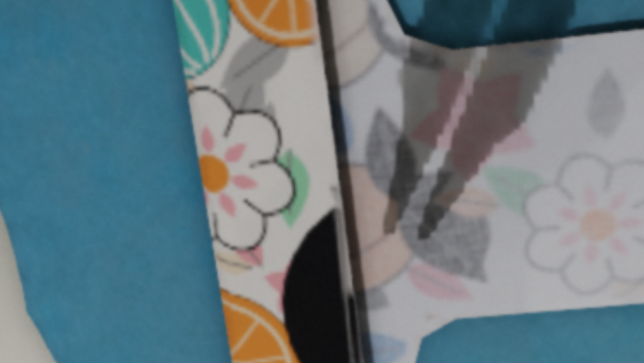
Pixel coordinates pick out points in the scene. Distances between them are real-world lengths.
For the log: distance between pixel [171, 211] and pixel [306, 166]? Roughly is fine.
2 inches
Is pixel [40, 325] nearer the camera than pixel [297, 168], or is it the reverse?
pixel [297, 168]
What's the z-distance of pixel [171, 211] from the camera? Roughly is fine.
10 inches
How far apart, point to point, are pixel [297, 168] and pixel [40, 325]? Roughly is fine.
5 inches
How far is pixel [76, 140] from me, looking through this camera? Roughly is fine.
10 inches
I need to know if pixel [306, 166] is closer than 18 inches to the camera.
yes
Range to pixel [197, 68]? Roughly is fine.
9 inches
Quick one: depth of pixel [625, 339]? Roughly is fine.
10 inches
